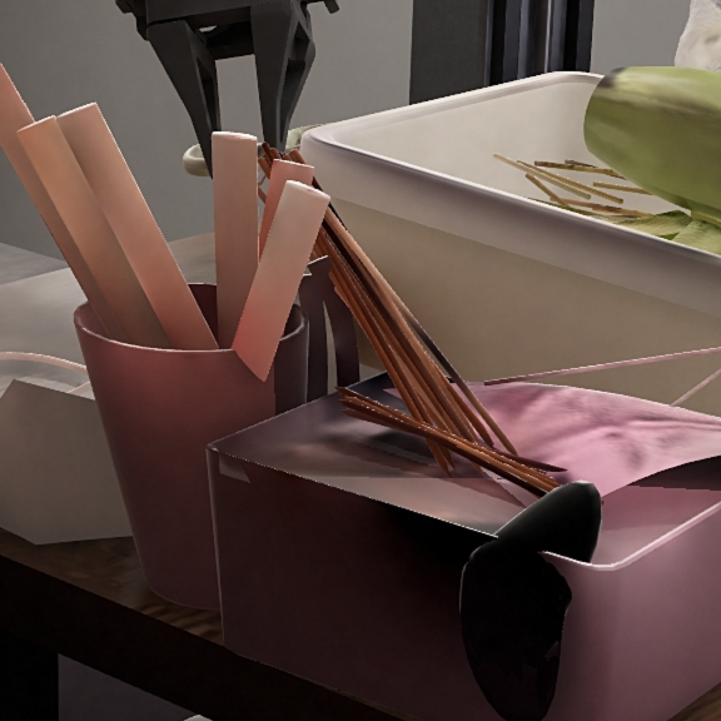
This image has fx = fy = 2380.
**Question:** Which is closest to the camera between the whole green gourd at pixel x=686, y=129 and the wooden skewers at pixel x=369, y=297?
**Answer:** Should be the wooden skewers.

**Question:** Compare the depth of the point at x=641, y=321 and the point at x=284, y=265; which is closer to the camera?
**Answer:** The nearer one is the point at x=284, y=265.

**Question:** Which one is more distant from the lens: the point at x=232, y=329 or the point at x=431, y=145?
**Answer:** Farther: the point at x=431, y=145

**Question:** Checking: how far is the point at x=536, y=245 from my camera right now?
**Answer:** Approximately 1030 mm.

**Question:** Q: distance between the whole green gourd at pixel x=686, y=129 and the point at x=293, y=551?
**Answer:** I'd say 324 mm.

**Question:** How far off is the point at x=100, y=344 from whoever took this picture?
**Answer:** I'd say 882 mm.

**Question:** The point at x=293, y=551 — depth?
**Answer:** I'd say 835 mm.

